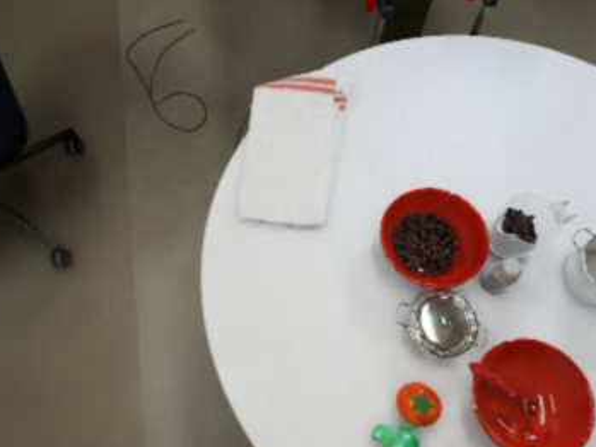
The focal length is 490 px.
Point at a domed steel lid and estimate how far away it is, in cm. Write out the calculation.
Pixel: (439, 318)
Edge pixels: (443, 288), (443, 358)
Apparent size = 358 - 288 = 70 px
Physical size ≈ 10.1 cm
Depth = focal length · physical size / apparent size = 490 · 10.1 / 70 = 70.7 cm
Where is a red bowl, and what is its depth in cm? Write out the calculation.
Pixel: (509, 427)
Edge pixels: (481, 427), (585, 375)
Apparent size = √((585 - 481)² + (427 - 375)²) = 116 px
Physical size ≈ 15.7 cm
Depth = focal length · physical size / apparent size = 490 · 15.7 / 116 = 66.3 cm
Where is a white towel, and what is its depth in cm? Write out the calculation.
Pixel: (272, 166)
Edge pixels: (247, 136), (337, 151)
Apparent size = √((337 - 247)² + (151 - 136)²) = 91 px
Physical size ≈ 15.8 cm
Depth = focal length · physical size / apparent size = 490 · 15.8 / 91 = 85.1 cm
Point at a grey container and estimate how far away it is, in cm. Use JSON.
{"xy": [499, 284], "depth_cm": 72.7}
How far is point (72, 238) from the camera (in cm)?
160.5
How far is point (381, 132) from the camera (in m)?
0.869
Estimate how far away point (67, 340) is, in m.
1.490
